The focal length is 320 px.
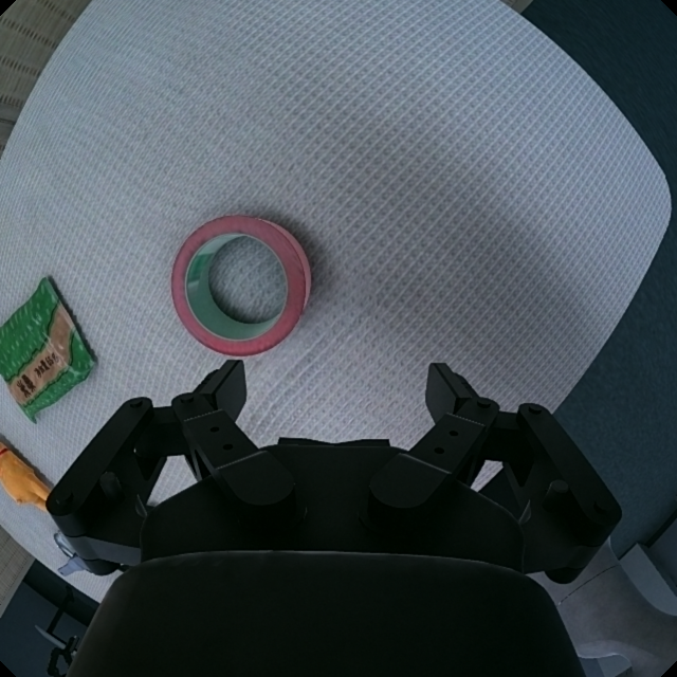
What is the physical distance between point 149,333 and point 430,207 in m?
0.28

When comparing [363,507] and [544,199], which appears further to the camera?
[544,199]

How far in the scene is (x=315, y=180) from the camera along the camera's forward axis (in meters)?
0.24

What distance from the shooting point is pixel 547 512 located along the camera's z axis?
0.197ft

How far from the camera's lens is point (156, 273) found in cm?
26.2

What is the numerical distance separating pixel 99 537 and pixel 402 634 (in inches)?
2.80

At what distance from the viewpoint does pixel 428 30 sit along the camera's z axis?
0.630 ft

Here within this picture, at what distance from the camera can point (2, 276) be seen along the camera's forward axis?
10.02 inches

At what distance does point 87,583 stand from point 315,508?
99.3 centimetres

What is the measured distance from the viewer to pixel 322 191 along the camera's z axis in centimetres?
24.4

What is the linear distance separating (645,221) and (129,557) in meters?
0.49

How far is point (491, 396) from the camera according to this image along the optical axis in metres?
0.30

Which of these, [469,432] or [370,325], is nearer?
[469,432]

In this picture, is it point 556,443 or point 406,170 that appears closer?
point 556,443

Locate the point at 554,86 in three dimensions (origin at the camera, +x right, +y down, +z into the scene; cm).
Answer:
(22.0, -25.6, 20.2)

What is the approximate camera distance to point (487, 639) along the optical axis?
0.053 ft

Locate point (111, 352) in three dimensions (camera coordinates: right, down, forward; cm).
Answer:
(-24.3, 1.5, 28.6)
